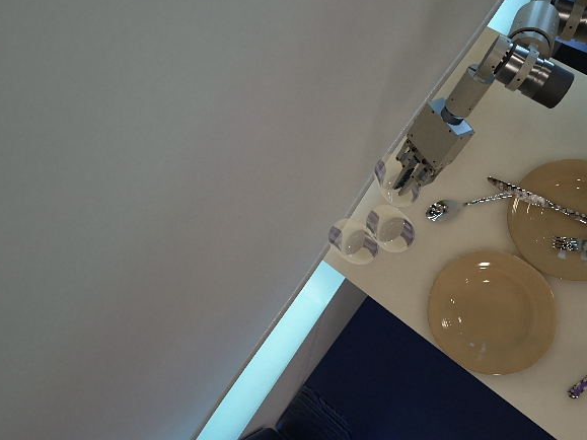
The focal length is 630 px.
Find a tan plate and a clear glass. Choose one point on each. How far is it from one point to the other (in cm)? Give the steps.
Tan plate: at (477, 310), depth ~ 118.4 cm
Clear glass: at (391, 237), depth ~ 126.7 cm
Gap in the image plane ~ 19.6 cm
Depth gap = 126.7 - 118.4 = 8.3 cm
Total distance = sqrt(gap in the image plane**2 + depth gap**2) = sqrt(19.6**2 + 8.3**2) = 21.3 cm
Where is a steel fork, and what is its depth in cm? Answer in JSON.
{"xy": [583, 241], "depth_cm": 113.8}
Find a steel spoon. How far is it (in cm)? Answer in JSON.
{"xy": [449, 208], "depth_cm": 124.4}
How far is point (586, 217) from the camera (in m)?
1.141
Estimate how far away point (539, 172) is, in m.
1.181
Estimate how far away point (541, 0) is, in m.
1.037
